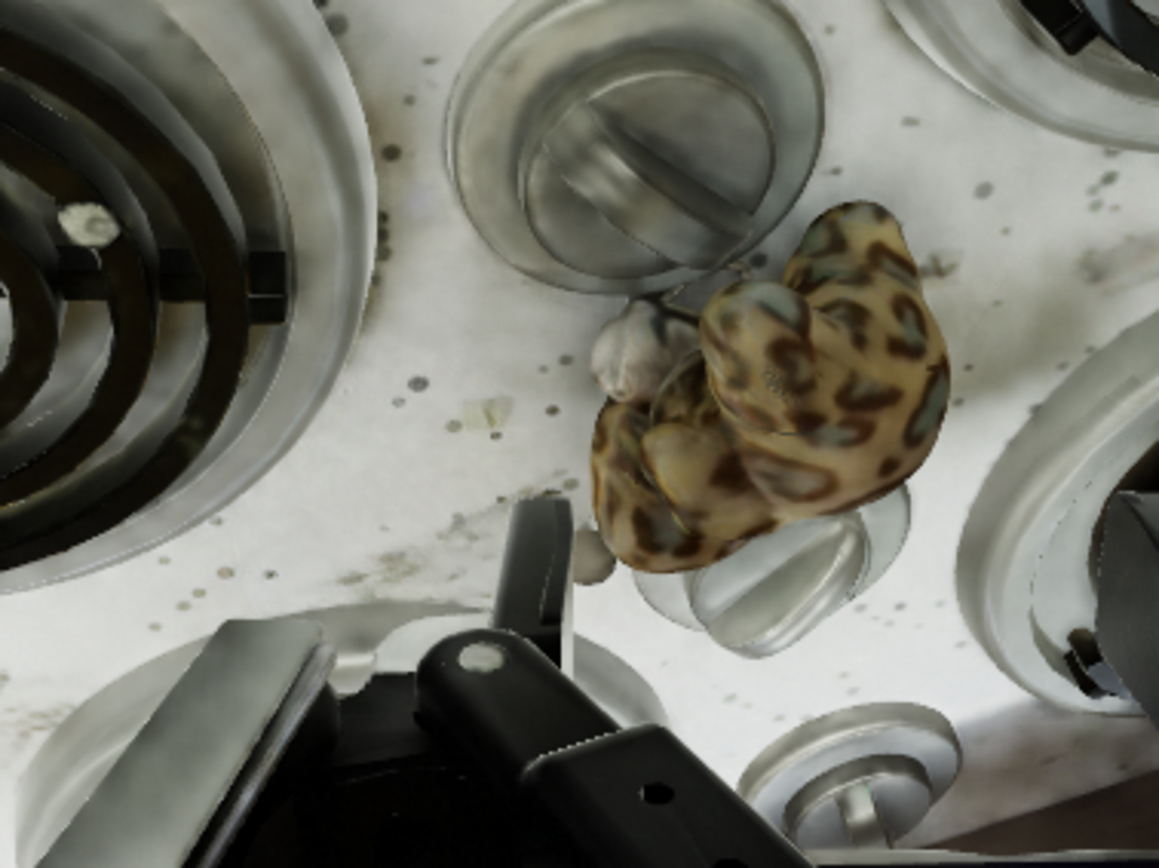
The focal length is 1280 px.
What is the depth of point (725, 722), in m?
0.280
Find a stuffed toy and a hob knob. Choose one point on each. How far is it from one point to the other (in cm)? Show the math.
Stuffed toy: pixel (835, 440), depth ≈ 16.3 cm
Hob knob: pixel (679, 188), depth ≈ 16.6 cm
Difference across the image ≈ 3.8 cm
Depth difference = 16.6 - 16.3 = 0.3 cm
Total distance = √(difference across the image² + depth difference²) = √(3.8² + 0.3²) = 3.8 cm
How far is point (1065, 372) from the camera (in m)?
0.230
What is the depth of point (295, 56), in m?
0.152
